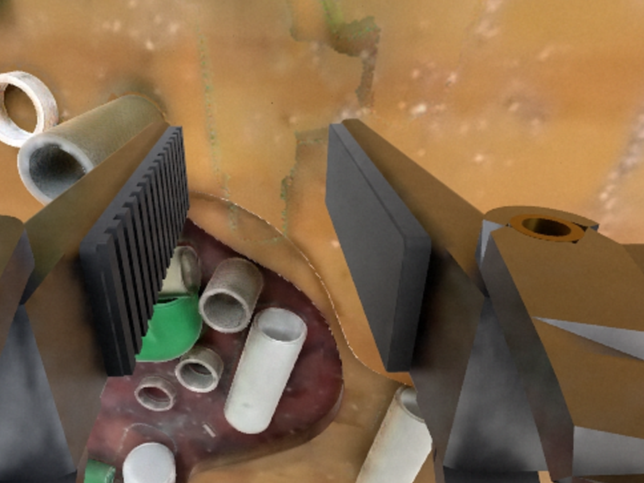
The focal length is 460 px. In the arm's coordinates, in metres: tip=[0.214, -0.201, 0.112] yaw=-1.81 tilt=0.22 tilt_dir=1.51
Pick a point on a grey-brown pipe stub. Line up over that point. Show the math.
Grey-brown pipe stub: at (226, 302)
Where the gripper would land: (294, 107)
Gap right in the image ≈ -0.032 m
Gap up in the image ≈ -0.096 m
Image right, in the arm's axes = (cos(yaw), sin(yaw)) = (cos(-1.81), sin(-1.81)) = (-0.237, -0.972)
Image up, in the arm's axes = (-sin(yaw), cos(yaw)) = (0.972, -0.237)
Move = gap right × image right + gap up × image up = -0.032 × (-0.237, -0.972) + (-0.096) × (0.972, -0.237) = (-0.086, 0.054) m
Goal = tip + move = (0.214, -0.201) + (-0.086, 0.054) = (0.128, -0.147) m
Length of the move = √((-0.086)² + 0.054²) = 0.102 m
Lined up before moving (within 0.02 m)? 0.102 ≥ 0.02, so no
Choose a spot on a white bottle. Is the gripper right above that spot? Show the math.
White bottle: at (145, 478)
Where the gripper would land: (294, 107)
Gap right in the image ≈ -0.088 m
Gap up in the image ≈ -0.227 m
Image right, in the arm's axes = (cos(yaw), sin(yaw)) = (cos(-1.81), sin(-1.81)) = (-0.237, -0.972)
Image up, in the arm's axes = (-sin(yaw), cos(yaw)) = (0.972, -0.237)
Move = gap right × image right + gap up × image up = -0.088 × (-0.237, -0.972) + (-0.227) × (0.972, -0.237) = (-0.200, 0.139) m
Goal = tip + move = (0.214, -0.201) + (-0.200, 0.139) = (0.014, -0.062) m
Length of the move = √((-0.200)² + 0.139²) = 0.244 m
Lined up (within 0.02 m)? 0.244 ≥ 0.02, so no
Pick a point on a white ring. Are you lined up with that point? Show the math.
White ring: at (29, 83)
Where the gripper would land: (294, 107)
Gap right in the image ≈ -0.101 m
Gap up in the image ≈ 0.007 m
Image right, in the arm's axes = (cos(yaw), sin(yaw)) = (cos(-1.81), sin(-1.81)) = (-0.237, -0.972)
Image up, in the arm's axes = (-sin(yaw), cos(yaw)) = (0.972, -0.237)
Move = gap right × image right + gap up × image up = -0.101 × (-0.237, -0.972) + 0.007 × (0.972, -0.237) = (0.031, 0.097) m
Goal = tip + move = (0.214, -0.201) + (0.031, 0.097) = (0.245, -0.104) m
Length of the move = √(0.031² + 0.097²) = 0.102 m
Lined up (within 0.02 m)? 0.102 ≥ 0.02, so no
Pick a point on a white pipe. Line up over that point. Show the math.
White pipe: at (268, 366)
Where the gripper would land: (294, 107)
Gap right in the image ≈ -0.009 m
Gap up in the image ≈ -0.120 m
Image right, in the arm's axes = (cos(yaw), sin(yaw)) = (cos(-1.81), sin(-1.81)) = (-0.237, -0.972)
Image up, in the arm's axes = (-sin(yaw), cos(yaw)) = (0.972, -0.237)
Move = gap right × image right + gap up × image up = -0.009 × (-0.237, -0.972) + (-0.120) × (0.972, -0.237) = (-0.115, 0.037) m
Goal = tip + move = (0.214, -0.201) + (-0.115, 0.037) = (0.099, -0.164) m
Length of the move = √((-0.115)² + 0.037²) = 0.121 m
Lined up before moving (within 0.02 m)? 0.121 ≥ 0.02, so no
